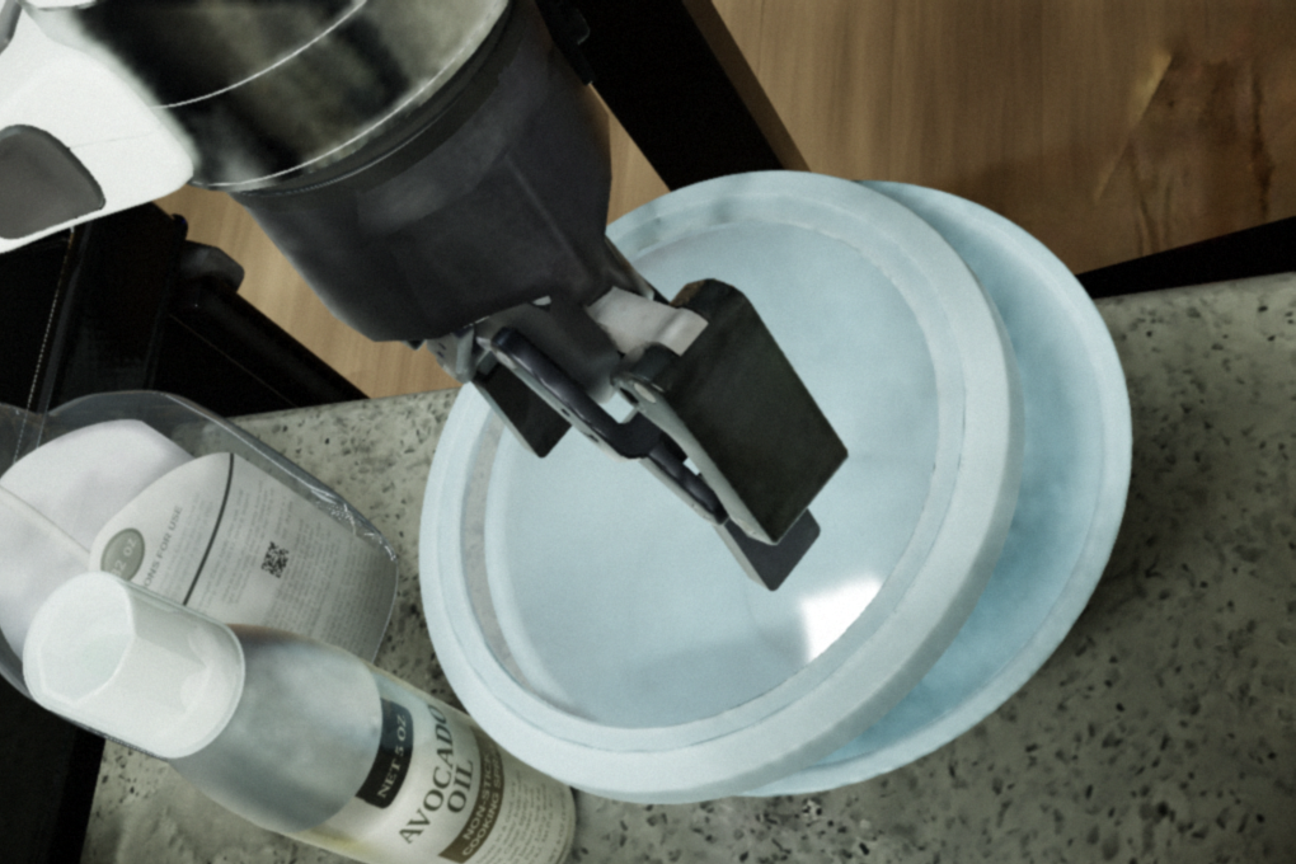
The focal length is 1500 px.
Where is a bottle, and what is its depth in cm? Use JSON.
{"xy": [123, 637], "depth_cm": 33.4}
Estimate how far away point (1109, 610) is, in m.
0.437
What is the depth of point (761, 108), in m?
1.023
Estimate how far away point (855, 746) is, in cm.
42.4
